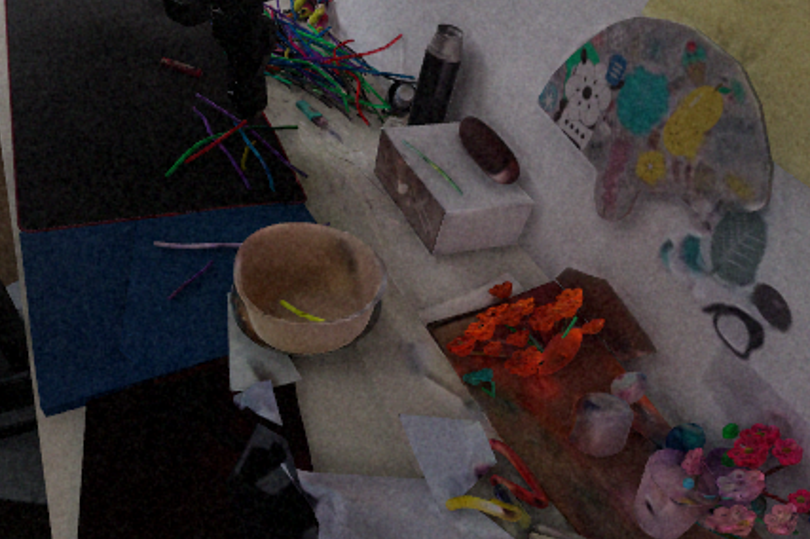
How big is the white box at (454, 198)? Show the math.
Real size ≈ 27.1 cm
Edges: (388, 127), (499, 246)
Size in pixels = √((499 - 388)² + (246 - 127)²) = 163 px
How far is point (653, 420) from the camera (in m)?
0.698
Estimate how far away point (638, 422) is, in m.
0.692
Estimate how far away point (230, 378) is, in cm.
60.7
